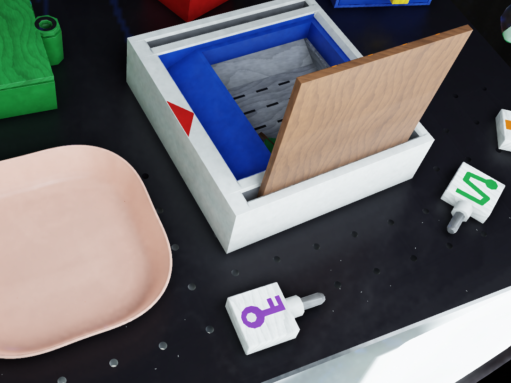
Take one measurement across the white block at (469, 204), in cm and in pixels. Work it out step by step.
Actual size ≈ 3.4 cm
Edge pixels: (445, 190), (489, 215)
Size in the image = sqrt((489 - 445)^2 + (215 - 190)^2) = 51 px
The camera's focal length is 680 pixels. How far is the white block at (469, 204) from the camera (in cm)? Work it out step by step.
Depth = focal length * actual size / size in the image = 680 * 3.4 / 51 = 45.3 cm
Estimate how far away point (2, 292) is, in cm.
40.5
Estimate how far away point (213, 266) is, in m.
0.437
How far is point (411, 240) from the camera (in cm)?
46.8
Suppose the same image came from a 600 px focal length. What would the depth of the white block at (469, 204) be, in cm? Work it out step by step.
Depth = focal length * actual size / size in the image = 600 * 3.4 / 51 = 40.0 cm
